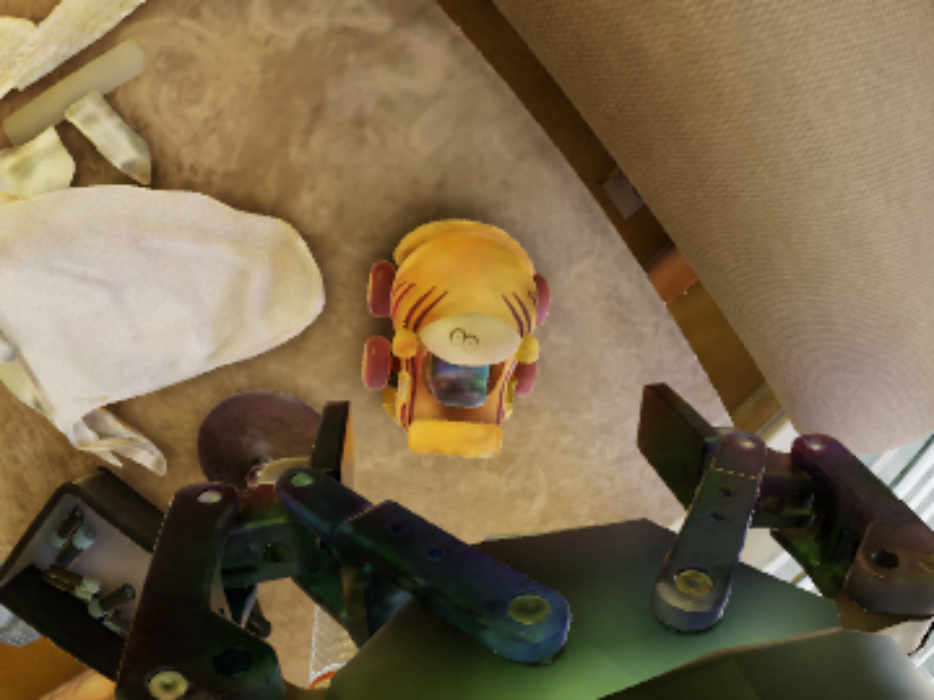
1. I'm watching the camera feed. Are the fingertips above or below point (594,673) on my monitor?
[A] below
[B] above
[B]
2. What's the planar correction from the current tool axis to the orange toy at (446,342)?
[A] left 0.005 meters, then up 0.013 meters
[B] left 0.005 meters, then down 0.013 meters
[B]
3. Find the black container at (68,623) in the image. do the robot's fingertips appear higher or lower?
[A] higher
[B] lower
[A]
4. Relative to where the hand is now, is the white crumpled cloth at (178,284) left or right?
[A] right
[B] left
[B]
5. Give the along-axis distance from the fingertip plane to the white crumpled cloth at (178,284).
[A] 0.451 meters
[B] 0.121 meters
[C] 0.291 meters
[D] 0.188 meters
[B]
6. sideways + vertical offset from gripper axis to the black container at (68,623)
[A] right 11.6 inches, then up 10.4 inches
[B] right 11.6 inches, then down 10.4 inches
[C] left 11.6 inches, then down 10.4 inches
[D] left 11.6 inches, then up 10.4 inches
[C]
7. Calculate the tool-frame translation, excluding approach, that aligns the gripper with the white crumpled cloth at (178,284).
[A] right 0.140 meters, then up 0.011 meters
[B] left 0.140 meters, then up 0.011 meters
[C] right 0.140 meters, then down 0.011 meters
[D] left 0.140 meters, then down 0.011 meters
[B]
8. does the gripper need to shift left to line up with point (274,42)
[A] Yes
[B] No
[A]
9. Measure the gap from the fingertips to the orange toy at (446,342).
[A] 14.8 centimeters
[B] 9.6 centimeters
[B]
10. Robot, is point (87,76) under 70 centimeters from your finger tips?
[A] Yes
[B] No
[A]
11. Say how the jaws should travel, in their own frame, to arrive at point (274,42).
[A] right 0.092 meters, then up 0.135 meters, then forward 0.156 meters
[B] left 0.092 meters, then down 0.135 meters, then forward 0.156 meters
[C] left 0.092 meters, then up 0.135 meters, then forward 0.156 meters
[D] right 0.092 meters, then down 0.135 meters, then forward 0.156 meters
[C]
